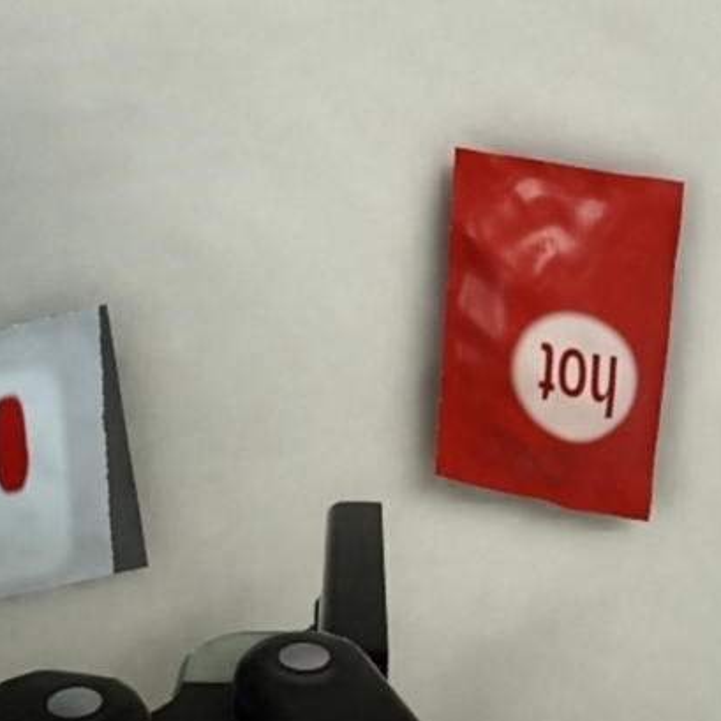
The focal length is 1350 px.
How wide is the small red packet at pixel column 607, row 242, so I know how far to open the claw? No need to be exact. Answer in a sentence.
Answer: It measures about 0.04 meters.
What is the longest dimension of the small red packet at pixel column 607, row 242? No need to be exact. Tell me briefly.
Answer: Around 0.06 meters, longest side.
